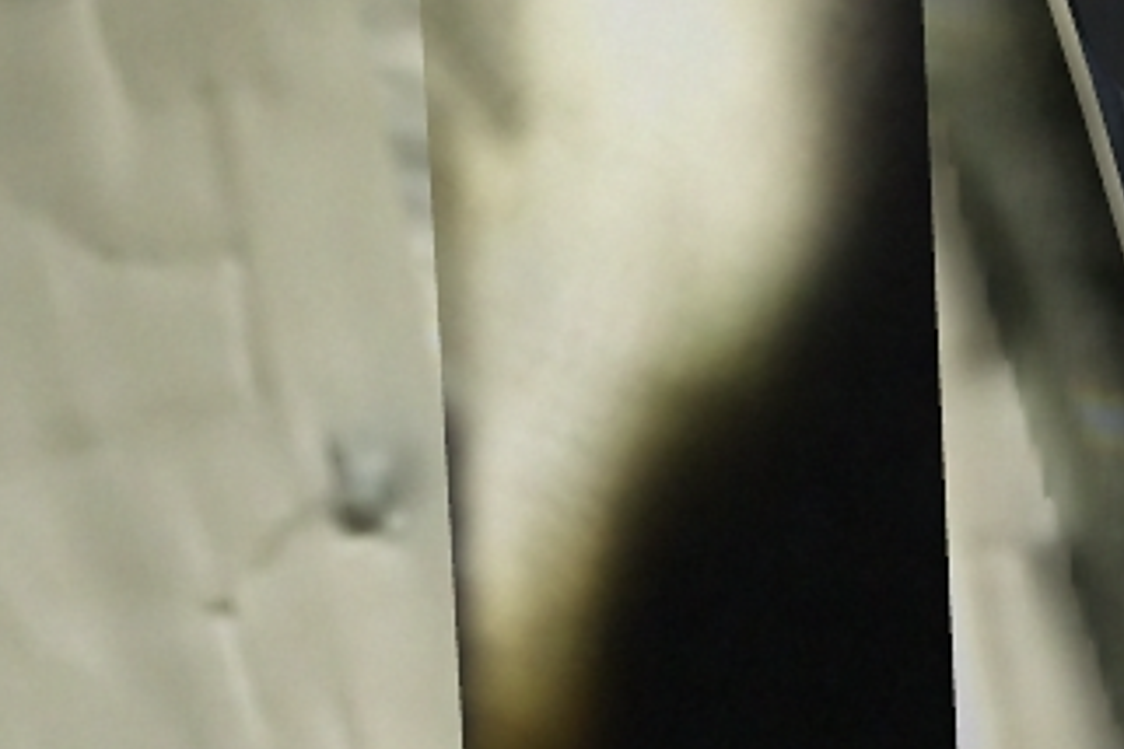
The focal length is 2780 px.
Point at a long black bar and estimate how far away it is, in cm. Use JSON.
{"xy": [761, 498], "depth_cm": 9.2}
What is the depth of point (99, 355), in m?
0.222
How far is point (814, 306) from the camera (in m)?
0.092
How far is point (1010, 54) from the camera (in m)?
0.213
